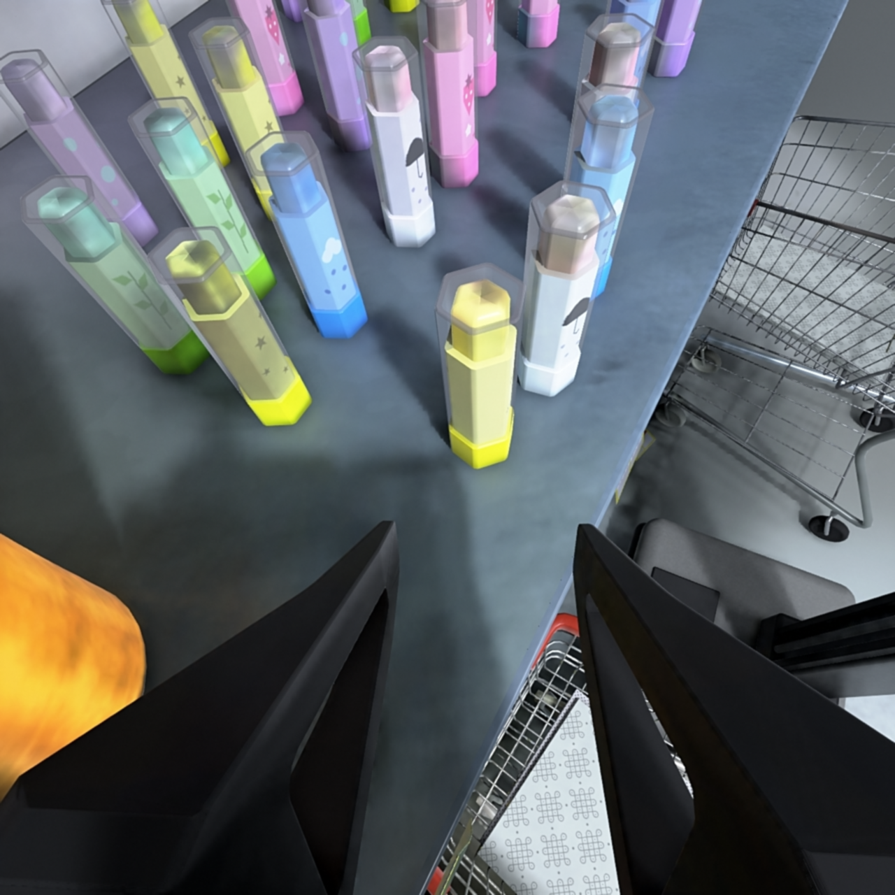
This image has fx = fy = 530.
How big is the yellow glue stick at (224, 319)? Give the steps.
True size: about 7.6 cm
Opposite edges: (173, 230), (285, 425)
Apparent size = sqrt((285 - 173)^2 + (425 - 230)^2) = 225 px
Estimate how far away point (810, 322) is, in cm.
114.4
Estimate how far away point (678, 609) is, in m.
0.074
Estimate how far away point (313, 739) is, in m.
0.093
